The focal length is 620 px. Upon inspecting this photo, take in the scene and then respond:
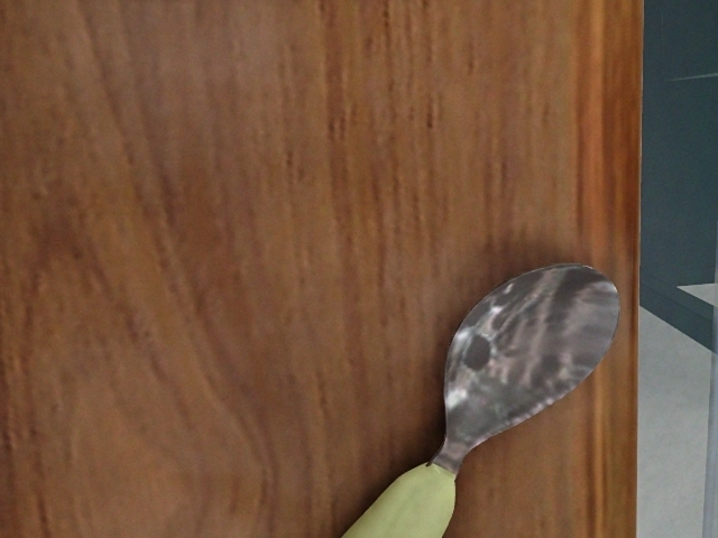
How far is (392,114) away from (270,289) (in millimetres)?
45

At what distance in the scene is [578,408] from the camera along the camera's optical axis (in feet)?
0.47

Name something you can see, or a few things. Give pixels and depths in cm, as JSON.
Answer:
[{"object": "green handled spoon", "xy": [486, 362], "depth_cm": 13.7}]

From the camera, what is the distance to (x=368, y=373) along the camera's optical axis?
14.0 centimetres

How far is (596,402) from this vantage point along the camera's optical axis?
0.464ft

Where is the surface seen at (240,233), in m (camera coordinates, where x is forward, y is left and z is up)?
(0.133, 0.025, 0.008)

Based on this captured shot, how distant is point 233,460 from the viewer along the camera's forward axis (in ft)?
0.47

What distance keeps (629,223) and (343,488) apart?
88 mm

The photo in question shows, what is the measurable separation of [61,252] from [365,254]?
0.216 feet

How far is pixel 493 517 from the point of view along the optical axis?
0.485ft

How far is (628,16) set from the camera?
0.404ft

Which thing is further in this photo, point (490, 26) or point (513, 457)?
point (513, 457)

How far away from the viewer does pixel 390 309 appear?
0.448ft

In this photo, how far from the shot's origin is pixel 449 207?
13.2 centimetres

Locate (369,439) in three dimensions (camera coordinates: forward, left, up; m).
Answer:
(0.143, -0.002, -0.040)
